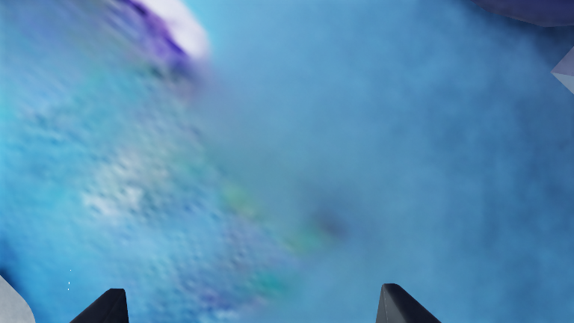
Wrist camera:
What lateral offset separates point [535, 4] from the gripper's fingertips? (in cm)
right by 16.9

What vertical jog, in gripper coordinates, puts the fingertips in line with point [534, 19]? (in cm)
down by 2.9

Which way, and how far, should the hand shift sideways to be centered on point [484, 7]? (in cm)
right by 16.4

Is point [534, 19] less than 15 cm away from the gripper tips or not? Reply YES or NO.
NO.

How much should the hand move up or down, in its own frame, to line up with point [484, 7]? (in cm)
down by 3.0

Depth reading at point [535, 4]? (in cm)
35.8

